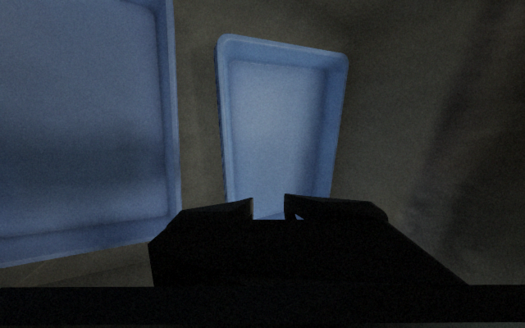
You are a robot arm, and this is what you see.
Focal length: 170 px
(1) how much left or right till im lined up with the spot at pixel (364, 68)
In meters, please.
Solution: 0.164 right
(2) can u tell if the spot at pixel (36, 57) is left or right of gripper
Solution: left
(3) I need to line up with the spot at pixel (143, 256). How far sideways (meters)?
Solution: 0.187 left
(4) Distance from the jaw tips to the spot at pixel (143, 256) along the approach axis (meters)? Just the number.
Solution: 0.097
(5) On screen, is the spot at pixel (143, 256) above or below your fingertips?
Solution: below
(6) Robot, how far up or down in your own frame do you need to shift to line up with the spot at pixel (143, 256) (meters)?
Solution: 0.137 down
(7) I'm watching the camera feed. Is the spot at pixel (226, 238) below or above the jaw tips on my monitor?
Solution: below
